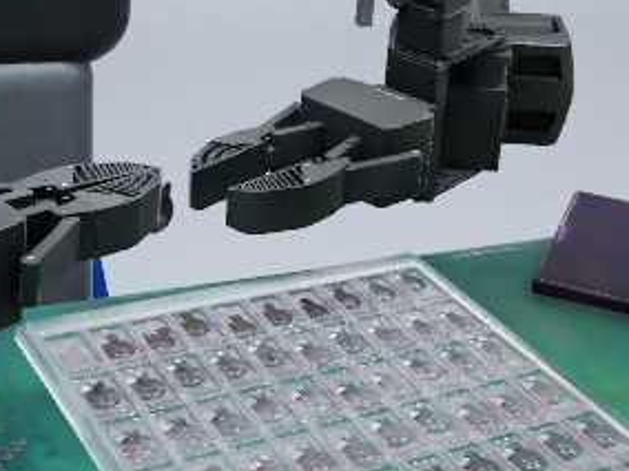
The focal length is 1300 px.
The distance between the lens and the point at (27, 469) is 67.2 centimetres.
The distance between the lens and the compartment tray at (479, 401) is 75.0 centimetres.
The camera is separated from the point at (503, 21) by 94.5 centimetres.
